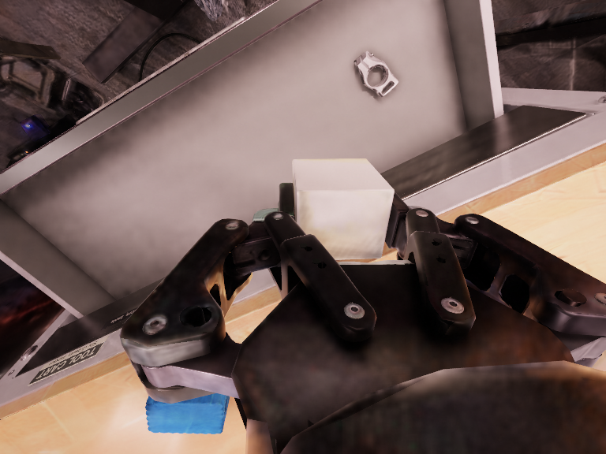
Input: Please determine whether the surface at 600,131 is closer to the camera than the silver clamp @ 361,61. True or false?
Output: true
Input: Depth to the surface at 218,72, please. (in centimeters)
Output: 32.0 cm.
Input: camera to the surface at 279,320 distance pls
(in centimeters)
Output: The camera is 7.3 cm from the surface at 279,320.
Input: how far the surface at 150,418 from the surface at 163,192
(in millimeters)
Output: 266 mm
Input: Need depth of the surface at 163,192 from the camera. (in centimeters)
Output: It's roughly 38.4 cm from the lens.
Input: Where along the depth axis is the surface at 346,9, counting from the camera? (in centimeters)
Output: Approximately 30.0 cm.
